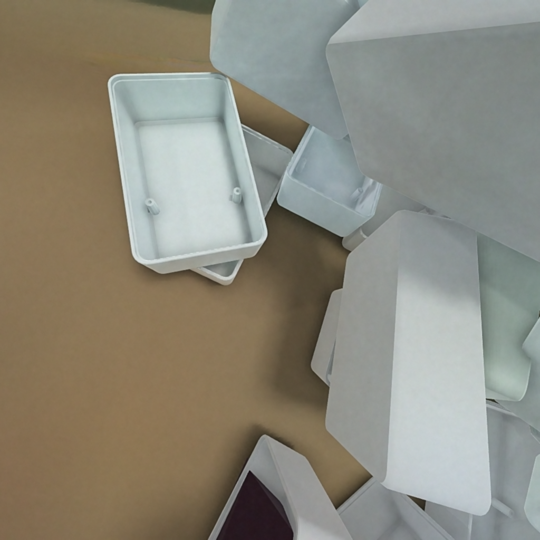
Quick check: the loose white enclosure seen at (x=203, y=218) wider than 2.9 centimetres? yes
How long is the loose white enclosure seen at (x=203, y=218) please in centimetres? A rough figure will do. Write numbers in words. nine centimetres
